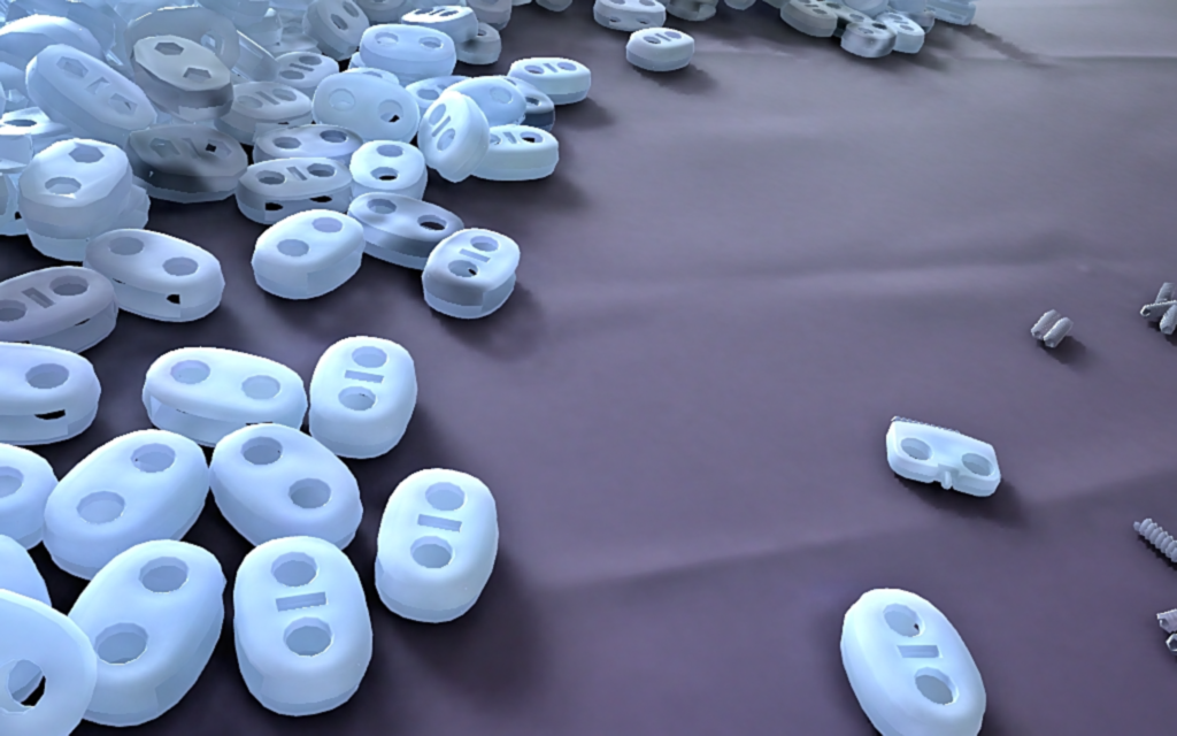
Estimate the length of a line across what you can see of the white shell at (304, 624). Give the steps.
Real size ≈ 1.5 cm
Opposite edges: (234, 635), (368, 615)
Size in the image = √((368 - 234)² + (635 - 615)²) = 135 px
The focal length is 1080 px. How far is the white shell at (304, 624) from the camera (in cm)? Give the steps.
Distance from the camera = focal length × real size / size in the image = 1080 × 1.5 / 135 = 12.0 cm
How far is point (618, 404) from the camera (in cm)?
17.9
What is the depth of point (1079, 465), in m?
0.190
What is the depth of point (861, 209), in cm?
25.8
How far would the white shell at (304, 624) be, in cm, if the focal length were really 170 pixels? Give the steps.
Distance from the camera = focal length × real size / size in the image = 170 × 1.5 / 135 = 1.9 cm
